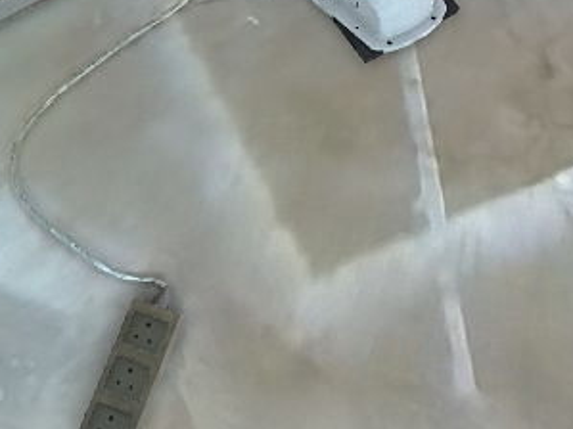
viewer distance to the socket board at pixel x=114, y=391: 848 millimetres
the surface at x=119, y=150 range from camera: 997 millimetres
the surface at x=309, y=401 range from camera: 880 millimetres
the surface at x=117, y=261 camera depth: 940 millimetres
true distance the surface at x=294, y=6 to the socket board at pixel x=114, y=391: 662 millimetres
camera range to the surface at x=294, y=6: 1076 millimetres
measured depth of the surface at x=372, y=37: 1036 millimetres
